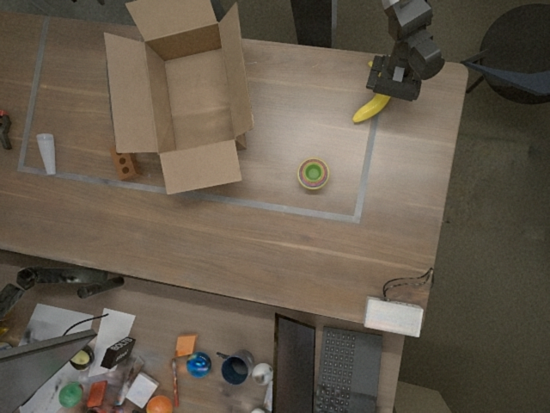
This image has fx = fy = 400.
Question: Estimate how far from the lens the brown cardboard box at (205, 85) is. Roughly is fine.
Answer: ~4ft

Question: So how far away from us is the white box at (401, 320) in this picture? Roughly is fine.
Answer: ~3ft

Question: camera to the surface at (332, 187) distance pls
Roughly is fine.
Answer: ~4ft

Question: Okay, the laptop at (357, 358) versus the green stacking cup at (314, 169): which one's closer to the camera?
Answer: The green stacking cup

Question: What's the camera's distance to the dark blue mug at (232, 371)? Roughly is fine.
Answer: ~4ft

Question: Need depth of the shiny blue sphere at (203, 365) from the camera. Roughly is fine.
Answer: ~4ft

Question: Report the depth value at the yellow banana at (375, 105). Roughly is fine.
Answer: ~3ft

